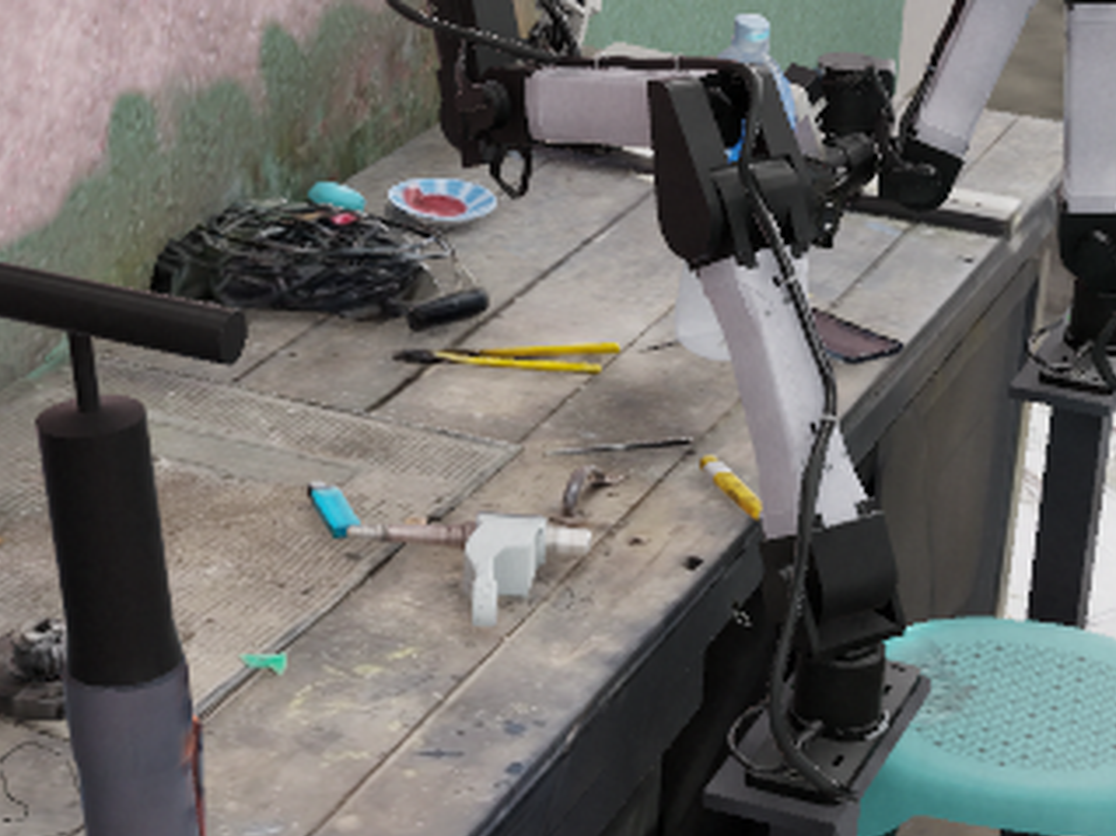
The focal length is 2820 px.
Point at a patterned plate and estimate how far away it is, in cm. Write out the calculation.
Pixel: (432, 208)
Edge pixels: (391, 201), (495, 201)
Size in the image = 495 − 391 = 104 px
Actual size ≈ 10.7 cm
Distance from the camera = focal length × actual size ÷ size in the image = 2820 × 10.7 ÷ 104 = 290.1 cm
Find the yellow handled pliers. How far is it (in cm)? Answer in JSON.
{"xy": [456, 355], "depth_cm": 255.6}
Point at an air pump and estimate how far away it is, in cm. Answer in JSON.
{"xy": [103, 449], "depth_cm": 141.1}
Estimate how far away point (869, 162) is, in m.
2.575
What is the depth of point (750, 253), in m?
1.916
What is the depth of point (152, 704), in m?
1.467
